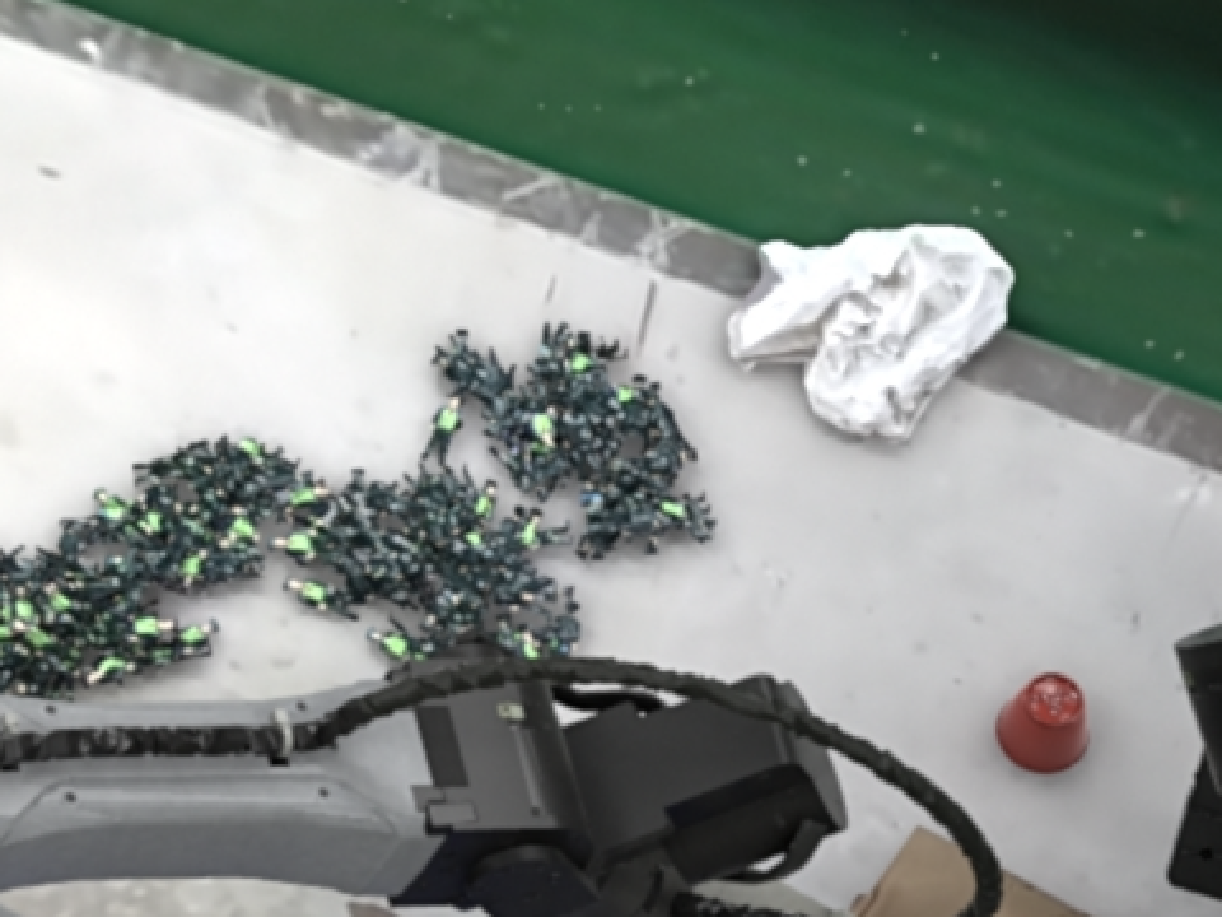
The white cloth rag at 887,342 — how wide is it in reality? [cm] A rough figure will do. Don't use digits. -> ten centimetres
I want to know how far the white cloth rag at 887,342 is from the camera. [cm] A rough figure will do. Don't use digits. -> two hundred nine centimetres
